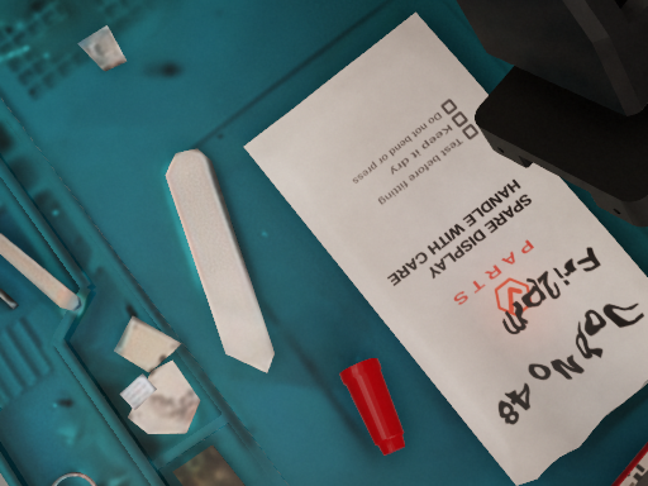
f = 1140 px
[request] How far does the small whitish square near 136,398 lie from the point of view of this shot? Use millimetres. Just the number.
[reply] 455
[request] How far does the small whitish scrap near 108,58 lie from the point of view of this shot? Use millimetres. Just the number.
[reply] 489
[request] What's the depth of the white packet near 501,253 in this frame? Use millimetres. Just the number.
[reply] 446
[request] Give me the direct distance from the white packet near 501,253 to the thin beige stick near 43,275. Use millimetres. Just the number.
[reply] 184
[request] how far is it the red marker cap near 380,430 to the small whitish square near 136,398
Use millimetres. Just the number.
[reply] 100
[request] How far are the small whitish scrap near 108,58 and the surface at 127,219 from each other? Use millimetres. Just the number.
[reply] 71
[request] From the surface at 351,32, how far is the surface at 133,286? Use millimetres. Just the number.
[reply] 140
